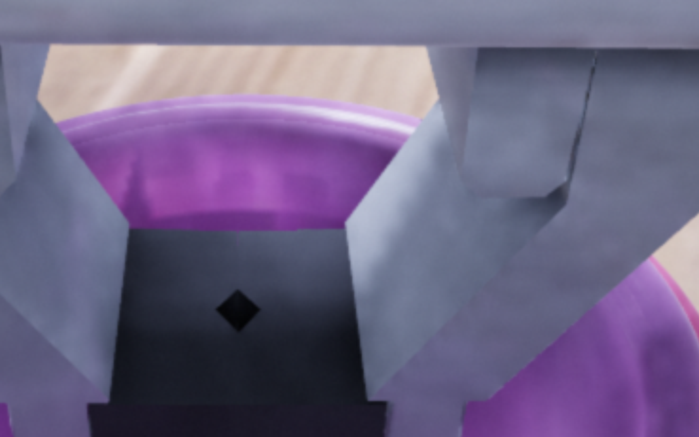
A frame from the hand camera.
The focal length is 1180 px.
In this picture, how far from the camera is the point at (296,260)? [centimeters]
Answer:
Depth: 8.5 centimetres.
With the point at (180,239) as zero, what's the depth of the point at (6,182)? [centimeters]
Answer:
I'd say -2.6 centimetres.
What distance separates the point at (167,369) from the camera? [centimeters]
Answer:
Depth: 7.6 centimetres.
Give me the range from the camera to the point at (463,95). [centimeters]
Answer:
Around 6.2 centimetres.
